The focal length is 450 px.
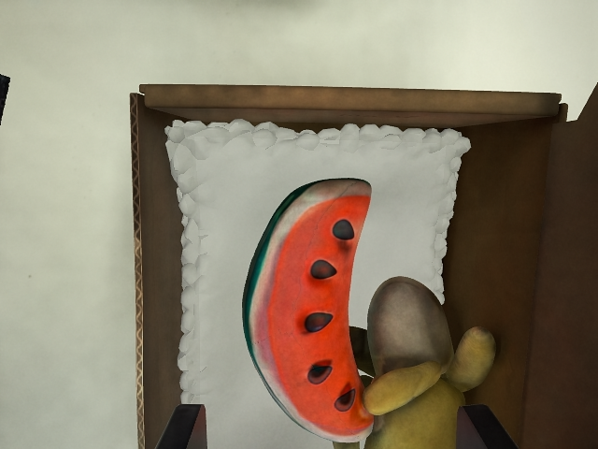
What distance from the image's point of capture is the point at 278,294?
19.8cm

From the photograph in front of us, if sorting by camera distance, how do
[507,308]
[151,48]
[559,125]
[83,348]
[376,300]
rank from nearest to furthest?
[559,125] → [507,308] → [376,300] → [151,48] → [83,348]

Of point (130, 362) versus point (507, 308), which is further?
point (130, 362)

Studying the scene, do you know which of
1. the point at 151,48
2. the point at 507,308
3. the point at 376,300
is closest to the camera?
the point at 507,308

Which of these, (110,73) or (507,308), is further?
(110,73)

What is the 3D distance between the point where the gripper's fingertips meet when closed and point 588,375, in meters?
0.098

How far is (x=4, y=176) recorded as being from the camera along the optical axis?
276 mm

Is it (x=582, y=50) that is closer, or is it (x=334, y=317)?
(x=334, y=317)

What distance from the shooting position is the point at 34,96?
0.881ft

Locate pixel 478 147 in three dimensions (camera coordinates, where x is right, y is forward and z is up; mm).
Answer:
(93, 231, 40)

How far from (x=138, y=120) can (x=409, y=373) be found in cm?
16.1

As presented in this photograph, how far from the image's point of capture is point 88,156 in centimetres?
27.4

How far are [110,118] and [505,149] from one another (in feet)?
0.725

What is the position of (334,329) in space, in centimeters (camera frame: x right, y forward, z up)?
(1.6, 20.8, -4.9)

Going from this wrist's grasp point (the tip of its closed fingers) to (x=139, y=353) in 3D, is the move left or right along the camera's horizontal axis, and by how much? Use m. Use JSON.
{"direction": "left", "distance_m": 0.070}

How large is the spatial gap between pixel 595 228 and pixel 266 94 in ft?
0.396

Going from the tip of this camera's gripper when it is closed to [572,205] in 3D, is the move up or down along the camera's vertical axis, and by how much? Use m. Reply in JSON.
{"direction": "up", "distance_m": 0.059}

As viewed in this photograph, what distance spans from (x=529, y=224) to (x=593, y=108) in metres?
0.051

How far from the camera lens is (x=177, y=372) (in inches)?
9.10

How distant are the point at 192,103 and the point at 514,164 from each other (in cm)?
13.8

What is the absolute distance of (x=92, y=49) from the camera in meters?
0.265

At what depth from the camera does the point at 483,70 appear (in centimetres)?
27.0

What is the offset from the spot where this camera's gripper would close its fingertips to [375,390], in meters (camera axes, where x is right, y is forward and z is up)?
(0.028, 0.091, -0.025)

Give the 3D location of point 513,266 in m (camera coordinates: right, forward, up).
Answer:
(0.093, 0.194, -0.018)

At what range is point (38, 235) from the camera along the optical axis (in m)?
0.282

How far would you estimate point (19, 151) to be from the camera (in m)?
0.273

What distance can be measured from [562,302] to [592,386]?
0.095 ft
